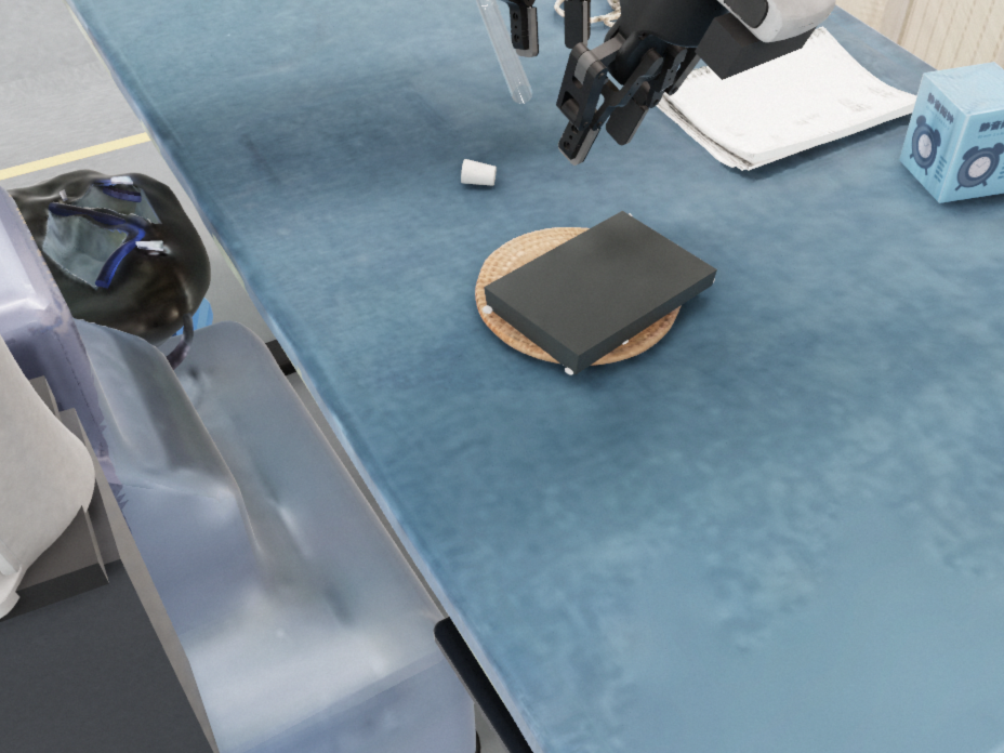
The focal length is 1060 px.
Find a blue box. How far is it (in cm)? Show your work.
Location: (990, 119)
Edge pixels: (941, 203), (992, 61)
Size in pixels = √((992 − 941)² + (203 − 61)²) = 151 px
Actual size ≈ 12.4 cm
Depth = focal length × actual size ÷ size in pixels = 1060 × 12.4 ÷ 151 = 87.0 cm
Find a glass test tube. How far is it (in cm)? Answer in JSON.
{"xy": [502, 50], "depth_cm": 101.4}
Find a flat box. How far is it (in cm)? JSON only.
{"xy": [613, 260], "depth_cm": 79.5}
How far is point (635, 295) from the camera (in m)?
0.769
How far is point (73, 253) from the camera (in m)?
1.180
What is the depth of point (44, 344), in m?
0.750
